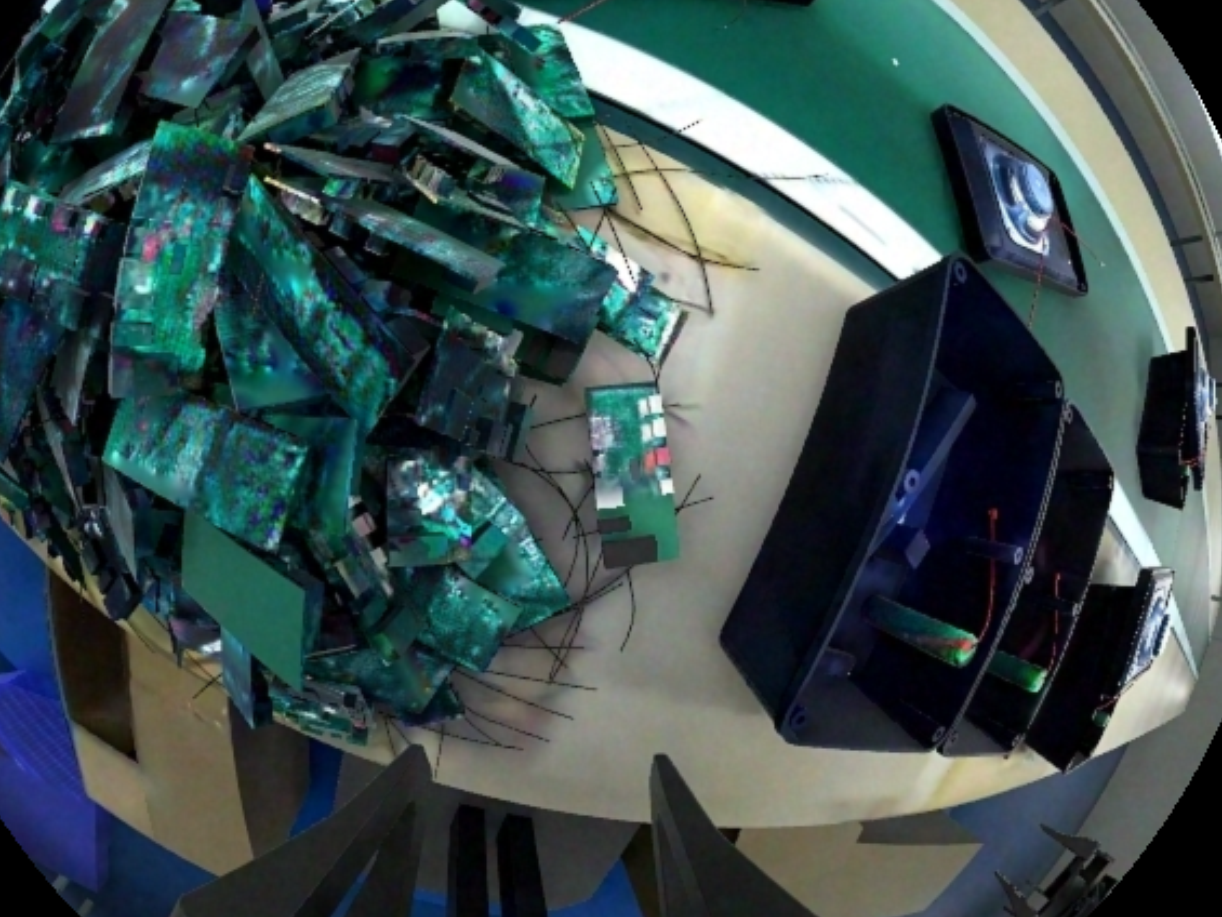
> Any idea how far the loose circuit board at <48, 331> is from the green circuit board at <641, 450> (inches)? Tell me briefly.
It's about 9.4in.
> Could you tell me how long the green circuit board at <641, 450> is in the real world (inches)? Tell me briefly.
I make the green circuit board at <641, 450> about 3.0in.
